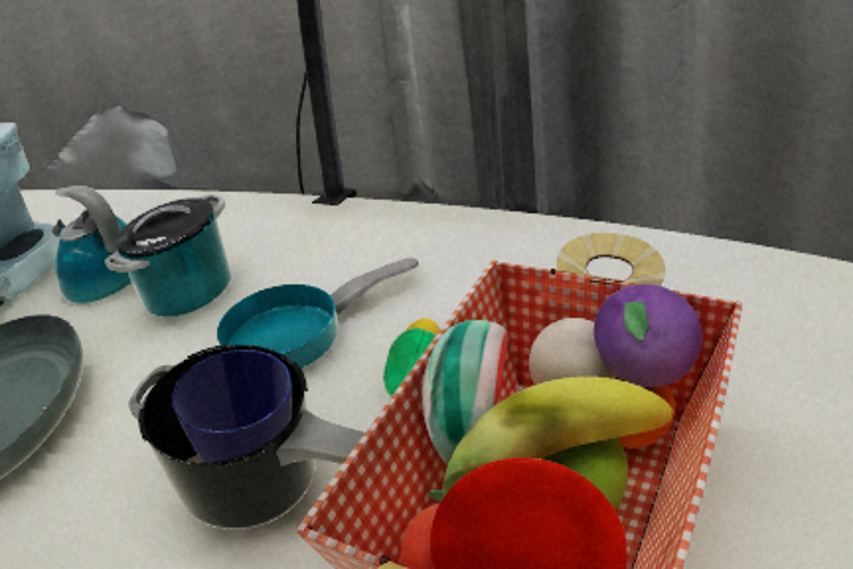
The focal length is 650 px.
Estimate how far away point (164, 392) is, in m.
0.425
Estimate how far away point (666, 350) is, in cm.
38.7
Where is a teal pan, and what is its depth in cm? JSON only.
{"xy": [275, 323], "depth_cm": 60.8}
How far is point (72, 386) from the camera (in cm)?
51.8
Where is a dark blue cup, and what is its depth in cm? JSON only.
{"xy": [241, 411], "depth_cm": 43.9}
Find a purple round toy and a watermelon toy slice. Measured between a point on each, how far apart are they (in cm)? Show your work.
Purple round toy: at (654, 334), depth ≈ 38.6 cm
Watermelon toy slice: at (455, 378), depth ≈ 37.9 cm
Gap in the image plane ≈ 12.3 cm
Depth gap = 38.6 - 37.9 = 0.7 cm
Distance = sqrt(gap in the image plane^2 + depth gap^2) = sqrt(12.3^2 + 0.7^2) = 12.3 cm
